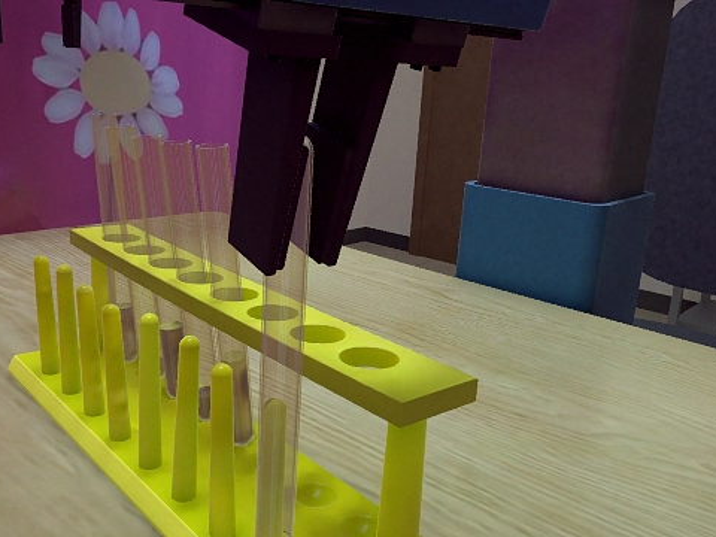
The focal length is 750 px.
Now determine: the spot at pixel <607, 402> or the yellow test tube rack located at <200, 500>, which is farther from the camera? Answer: spot at pixel <607, 402>
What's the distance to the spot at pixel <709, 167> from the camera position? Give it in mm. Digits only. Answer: 1414
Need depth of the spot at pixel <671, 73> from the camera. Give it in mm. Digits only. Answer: 1453
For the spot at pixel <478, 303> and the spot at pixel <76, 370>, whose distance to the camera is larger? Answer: spot at pixel <478, 303>
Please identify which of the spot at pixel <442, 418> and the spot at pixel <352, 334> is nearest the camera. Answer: spot at pixel <352, 334>
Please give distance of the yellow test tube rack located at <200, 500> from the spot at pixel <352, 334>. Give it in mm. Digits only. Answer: 98
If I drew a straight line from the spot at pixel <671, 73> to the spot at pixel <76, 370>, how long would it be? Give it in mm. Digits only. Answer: 1356
